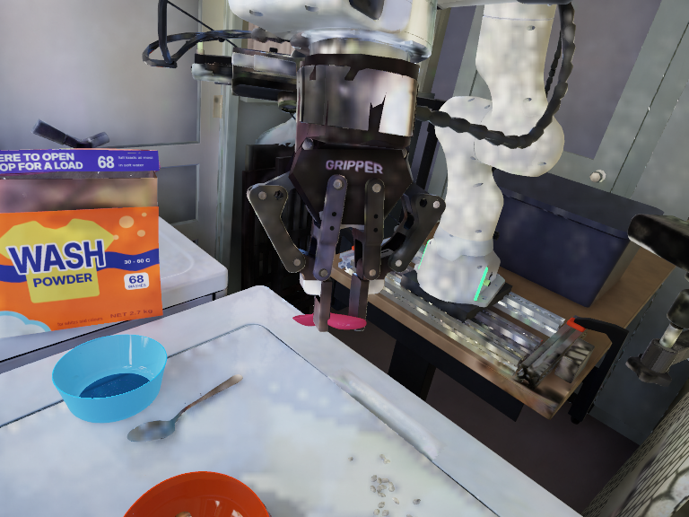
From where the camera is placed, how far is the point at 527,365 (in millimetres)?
808

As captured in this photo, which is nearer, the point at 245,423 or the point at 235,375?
the point at 245,423

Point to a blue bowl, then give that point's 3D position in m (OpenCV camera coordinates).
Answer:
(87, 387), at (-0.312, 0.156, 0.545)

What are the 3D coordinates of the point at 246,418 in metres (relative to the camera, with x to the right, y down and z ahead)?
(-0.117, 0.191, 0.534)

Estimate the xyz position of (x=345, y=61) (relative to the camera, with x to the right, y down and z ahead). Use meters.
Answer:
(0.001, -0.108, 0.247)

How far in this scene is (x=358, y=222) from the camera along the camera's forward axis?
0.965 feet

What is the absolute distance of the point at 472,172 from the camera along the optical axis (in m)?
0.861

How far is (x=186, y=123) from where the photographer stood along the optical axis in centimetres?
161.4

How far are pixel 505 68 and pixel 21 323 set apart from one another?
31.69 inches

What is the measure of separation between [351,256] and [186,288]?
442 mm

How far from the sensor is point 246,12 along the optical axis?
218 millimetres

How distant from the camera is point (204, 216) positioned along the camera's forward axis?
1834 mm

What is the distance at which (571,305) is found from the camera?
111.1 cm

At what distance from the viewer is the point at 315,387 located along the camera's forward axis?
606 mm

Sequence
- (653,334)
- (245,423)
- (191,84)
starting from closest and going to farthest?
1. (245,423)
2. (191,84)
3. (653,334)

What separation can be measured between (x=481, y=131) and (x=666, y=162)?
163.2cm

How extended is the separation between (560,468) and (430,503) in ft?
5.034

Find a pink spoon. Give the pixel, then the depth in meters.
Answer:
(342,322), 0.285 meters

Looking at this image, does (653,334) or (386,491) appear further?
(653,334)
